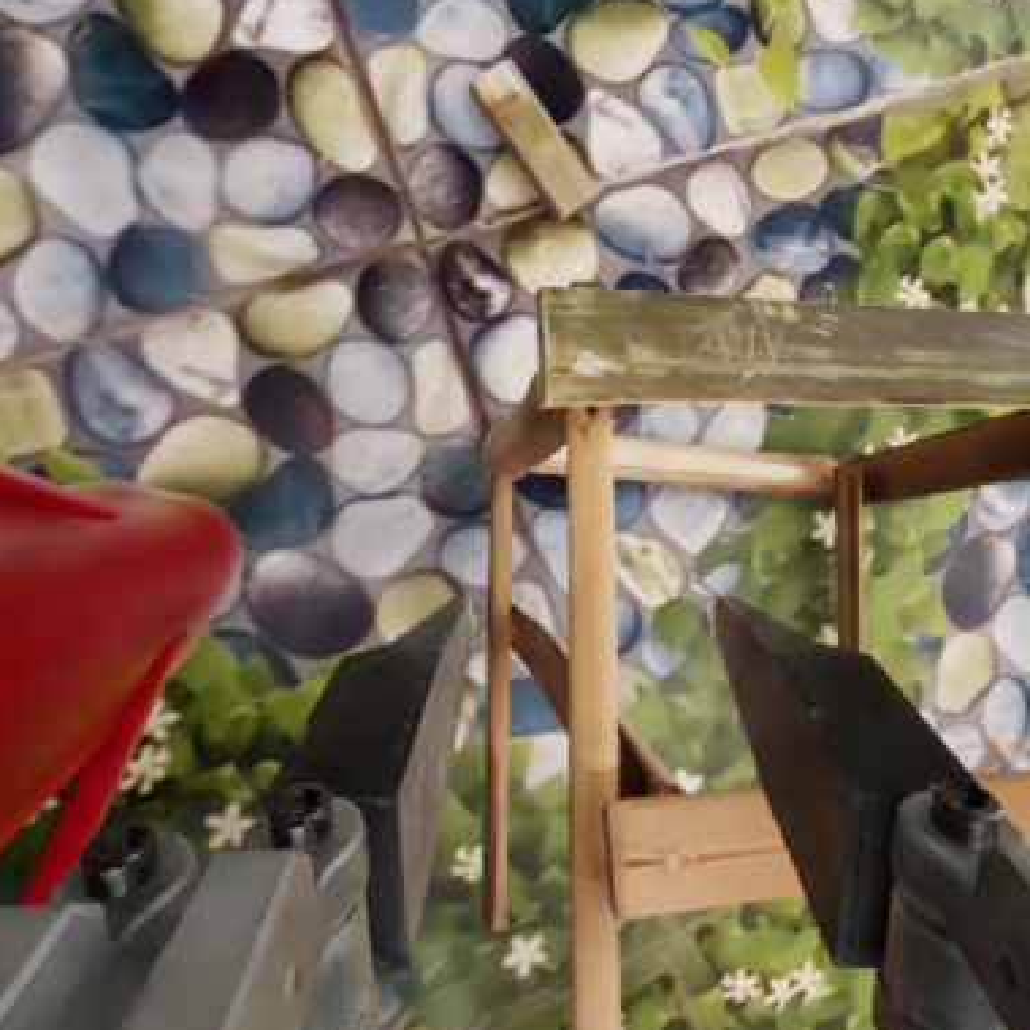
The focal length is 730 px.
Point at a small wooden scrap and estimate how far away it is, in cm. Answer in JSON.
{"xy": [554, 158], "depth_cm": 36.6}
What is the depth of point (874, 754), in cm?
7.4
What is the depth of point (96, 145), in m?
0.33
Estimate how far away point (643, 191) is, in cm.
39.1
